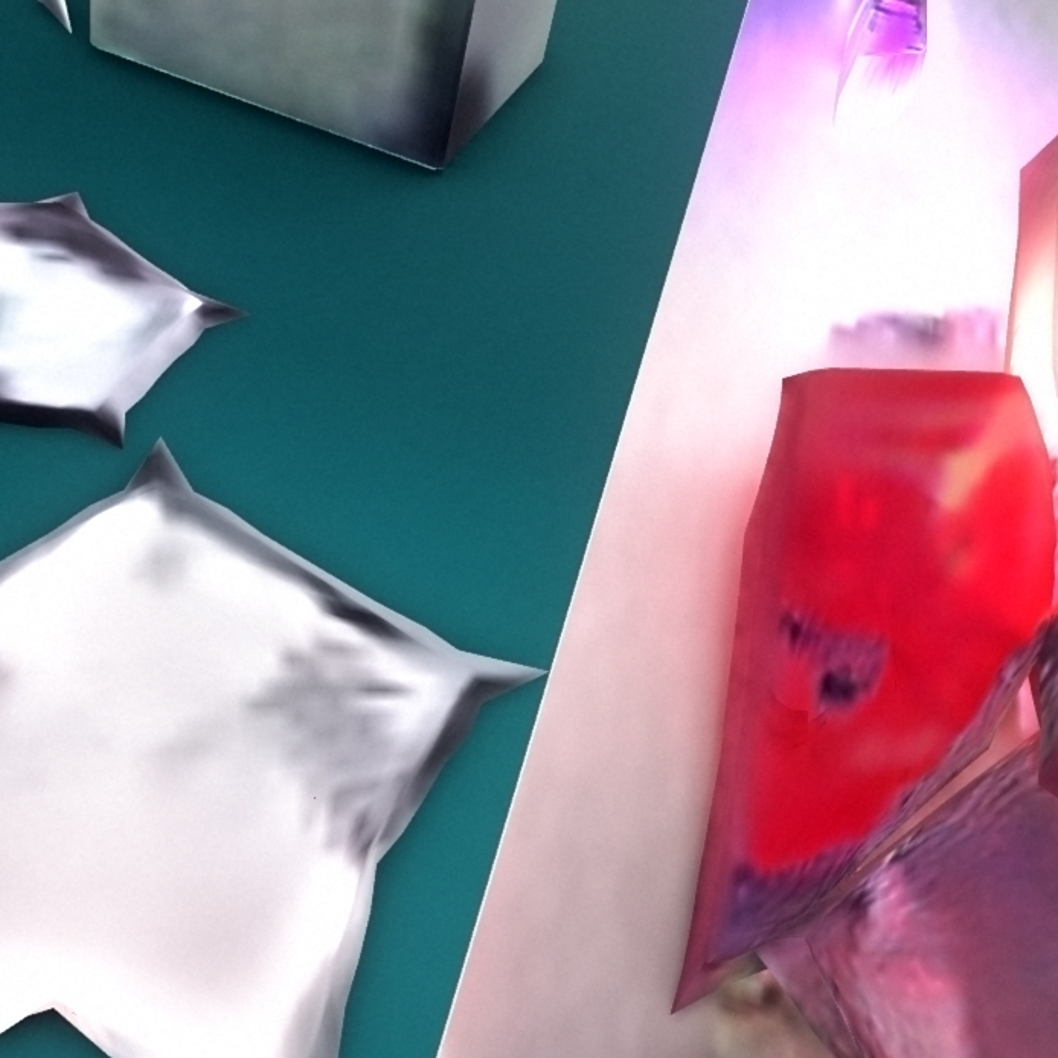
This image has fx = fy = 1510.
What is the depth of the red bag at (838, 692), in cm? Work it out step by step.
Physical size ≈ 25.0 cm
Opposite edges: (728, 676), (1003, 718)
Apparent size = √((1003 − 728)² + (718 − 676)²) = 278 px
Distance = focal length × physical size ÷ apparent size = 1510 × 25.0 ÷ 278 = 135.8 cm
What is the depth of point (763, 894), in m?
1.184
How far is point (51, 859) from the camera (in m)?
0.343
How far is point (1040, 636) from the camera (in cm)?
139.3
